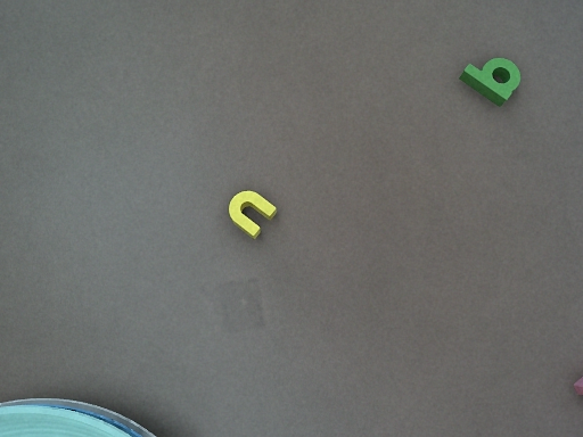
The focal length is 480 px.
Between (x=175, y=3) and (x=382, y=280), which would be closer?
(x=382, y=280)

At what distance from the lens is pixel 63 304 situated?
0.917ft

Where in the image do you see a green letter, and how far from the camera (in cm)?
(498, 97), 31.1 cm

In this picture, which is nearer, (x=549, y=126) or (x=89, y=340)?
(x=89, y=340)

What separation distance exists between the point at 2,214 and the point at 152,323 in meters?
0.12

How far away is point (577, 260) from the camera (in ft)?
0.97

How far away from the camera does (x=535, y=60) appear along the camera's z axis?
32.8 centimetres

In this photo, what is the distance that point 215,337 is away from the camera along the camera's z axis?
278 millimetres

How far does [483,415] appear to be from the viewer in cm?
27.1

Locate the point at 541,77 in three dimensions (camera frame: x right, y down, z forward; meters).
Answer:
(0.170, -0.096, 0.325)

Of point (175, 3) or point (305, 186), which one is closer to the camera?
point (305, 186)

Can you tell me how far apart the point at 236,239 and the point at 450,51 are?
0.640 ft

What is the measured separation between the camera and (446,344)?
0.28 m

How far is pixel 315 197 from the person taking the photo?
30.0 centimetres

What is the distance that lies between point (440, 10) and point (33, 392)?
1.166 ft

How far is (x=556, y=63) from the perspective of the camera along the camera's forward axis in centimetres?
32.8

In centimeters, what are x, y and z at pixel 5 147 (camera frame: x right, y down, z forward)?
(-18.2, -4.5, 30.2)
